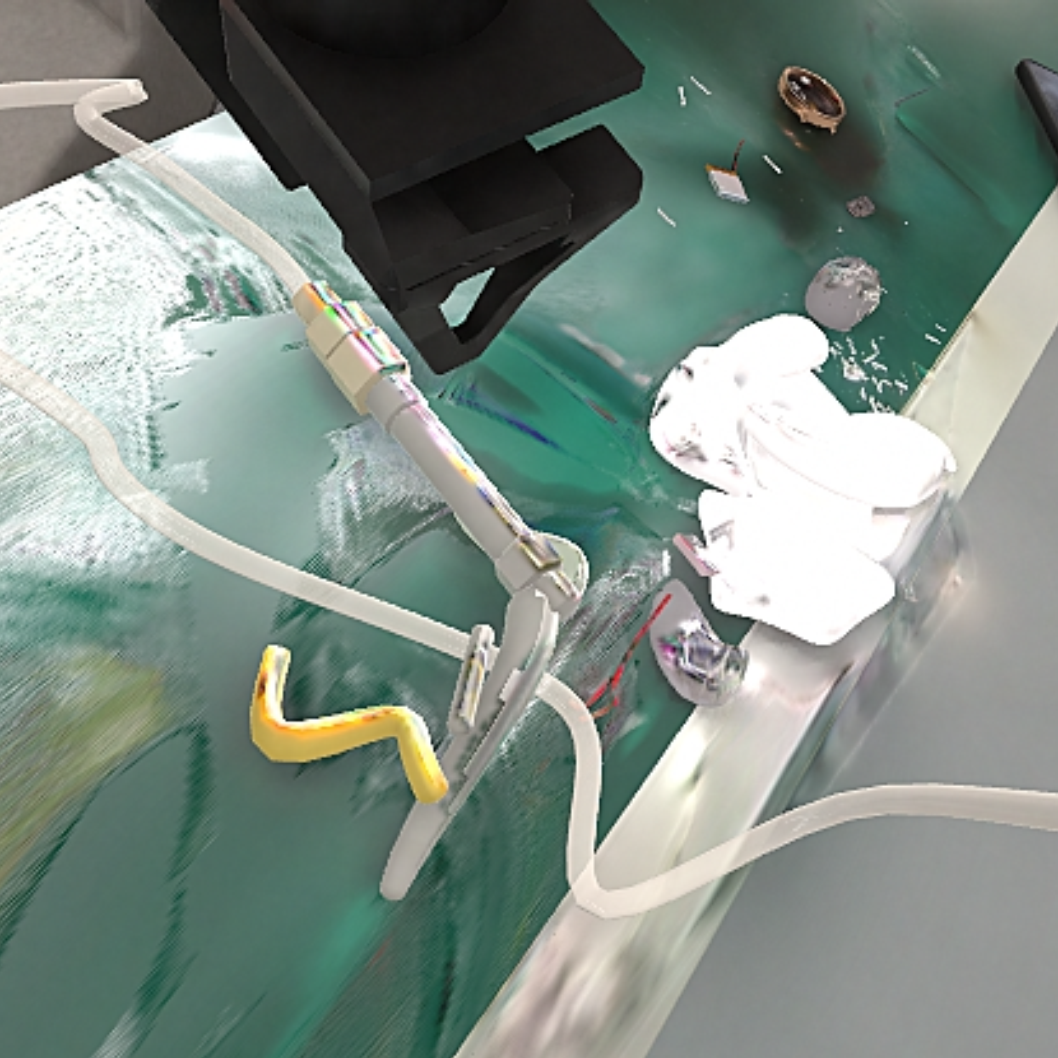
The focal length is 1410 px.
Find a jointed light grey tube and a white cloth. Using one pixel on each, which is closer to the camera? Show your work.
Jointed light grey tube: pixel (342, 332), depth ≈ 50.5 cm
White cloth: pixel (771, 465), depth ≈ 61.8 cm
Compare the depths: 50.5 < 61.8
Answer: jointed light grey tube
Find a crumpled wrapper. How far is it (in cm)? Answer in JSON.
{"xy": [692, 656], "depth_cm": 51.9}
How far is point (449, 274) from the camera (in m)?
0.294
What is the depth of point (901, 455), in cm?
64.5
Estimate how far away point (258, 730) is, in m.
0.404
